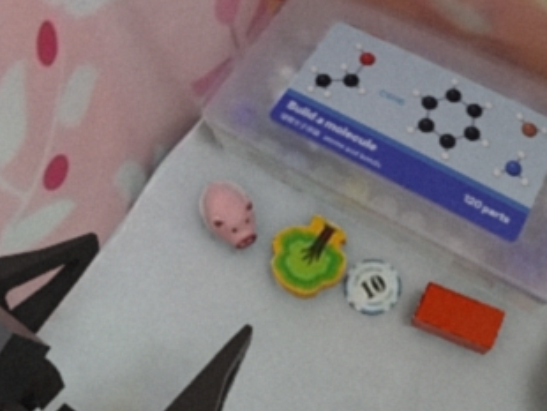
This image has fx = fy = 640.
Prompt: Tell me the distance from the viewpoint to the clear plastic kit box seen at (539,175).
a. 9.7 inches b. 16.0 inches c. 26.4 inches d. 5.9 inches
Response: b. 16.0 inches

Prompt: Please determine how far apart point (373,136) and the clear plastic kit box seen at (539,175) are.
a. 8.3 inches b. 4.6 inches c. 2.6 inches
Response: b. 4.6 inches

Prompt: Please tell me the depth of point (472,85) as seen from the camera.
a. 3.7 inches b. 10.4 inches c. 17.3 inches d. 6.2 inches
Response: c. 17.3 inches

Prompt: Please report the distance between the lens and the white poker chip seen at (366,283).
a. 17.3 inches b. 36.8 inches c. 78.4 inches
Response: a. 17.3 inches

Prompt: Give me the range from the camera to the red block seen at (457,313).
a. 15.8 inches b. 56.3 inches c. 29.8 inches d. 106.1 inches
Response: a. 15.8 inches

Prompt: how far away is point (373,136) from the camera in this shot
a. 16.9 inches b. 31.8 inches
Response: a. 16.9 inches

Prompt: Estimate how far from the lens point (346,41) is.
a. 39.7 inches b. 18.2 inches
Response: b. 18.2 inches

